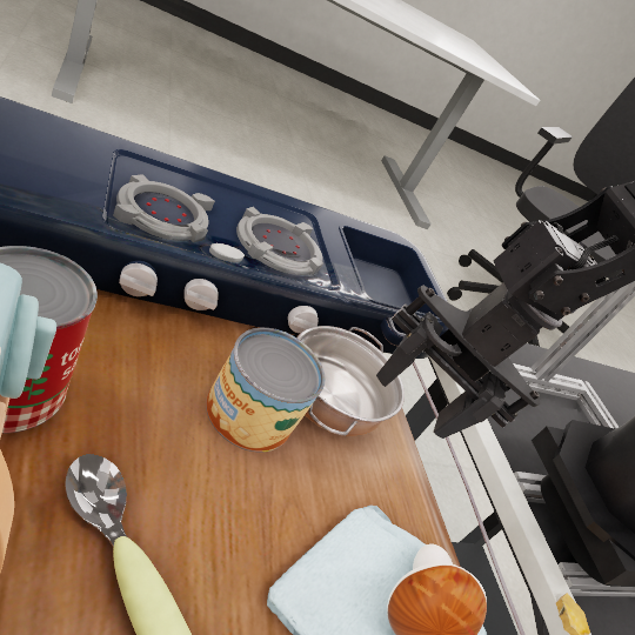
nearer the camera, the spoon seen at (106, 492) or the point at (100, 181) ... The spoon seen at (106, 492)
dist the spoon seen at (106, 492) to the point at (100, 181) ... 25.9 cm
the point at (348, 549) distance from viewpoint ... 36.7 cm
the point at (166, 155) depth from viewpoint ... 55.5 cm
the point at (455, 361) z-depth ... 36.1 cm
